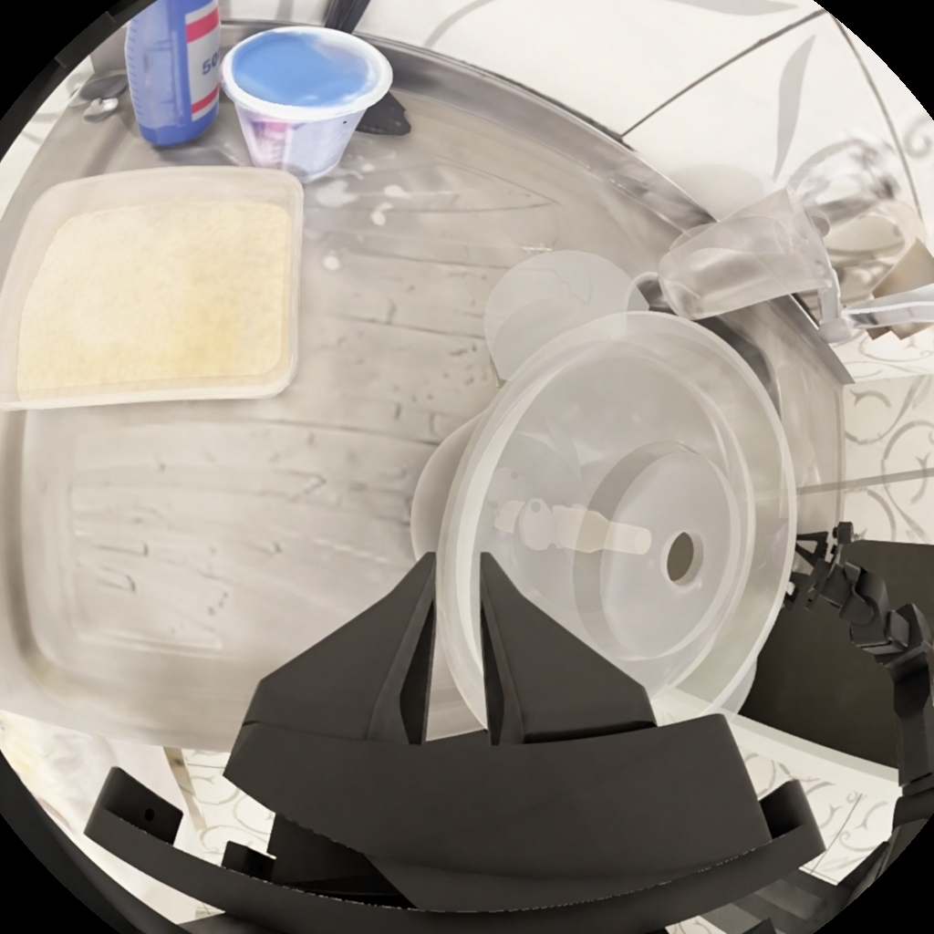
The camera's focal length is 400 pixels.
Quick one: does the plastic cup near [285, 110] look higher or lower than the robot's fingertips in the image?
higher
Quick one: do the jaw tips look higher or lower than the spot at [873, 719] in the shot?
higher
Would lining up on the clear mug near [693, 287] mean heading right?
yes
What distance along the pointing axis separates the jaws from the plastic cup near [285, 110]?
11.9 centimetres
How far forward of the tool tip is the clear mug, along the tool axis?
30.3 centimetres
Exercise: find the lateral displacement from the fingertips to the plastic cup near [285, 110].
left 9.7 centimetres
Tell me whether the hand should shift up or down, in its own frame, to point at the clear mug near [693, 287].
up
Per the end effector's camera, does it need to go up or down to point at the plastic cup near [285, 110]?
up
